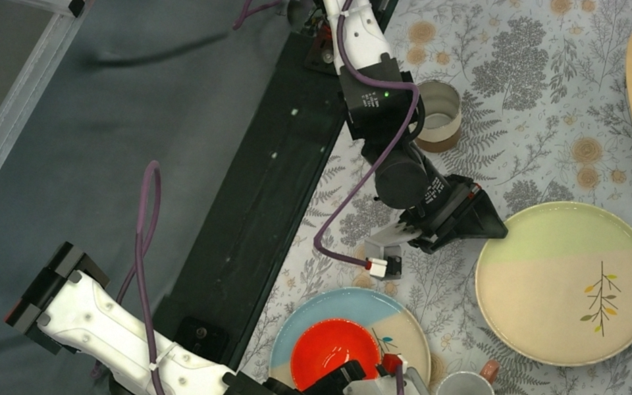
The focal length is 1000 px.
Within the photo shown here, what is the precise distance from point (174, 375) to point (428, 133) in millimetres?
588

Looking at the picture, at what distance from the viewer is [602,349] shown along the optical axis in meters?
1.148

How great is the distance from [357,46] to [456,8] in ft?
1.436

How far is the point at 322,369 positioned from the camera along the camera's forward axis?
1.276 metres

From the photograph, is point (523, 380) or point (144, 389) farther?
point (523, 380)

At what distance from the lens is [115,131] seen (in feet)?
4.958

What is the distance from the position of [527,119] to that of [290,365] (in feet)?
1.565

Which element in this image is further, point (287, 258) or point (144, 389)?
point (287, 258)

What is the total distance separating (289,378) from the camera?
1290 millimetres

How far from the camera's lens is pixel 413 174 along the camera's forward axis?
42.18 inches

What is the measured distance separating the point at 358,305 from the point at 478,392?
0.648ft

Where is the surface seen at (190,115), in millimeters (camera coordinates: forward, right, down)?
(1499, -188, -123)

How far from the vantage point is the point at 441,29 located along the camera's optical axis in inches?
57.99

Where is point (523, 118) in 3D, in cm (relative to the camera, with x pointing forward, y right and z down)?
(138.9, 28.8, -11.0)

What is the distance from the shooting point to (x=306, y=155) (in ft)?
4.697

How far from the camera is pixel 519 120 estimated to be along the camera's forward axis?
1388 mm

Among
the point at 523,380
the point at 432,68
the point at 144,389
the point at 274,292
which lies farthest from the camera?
the point at 432,68
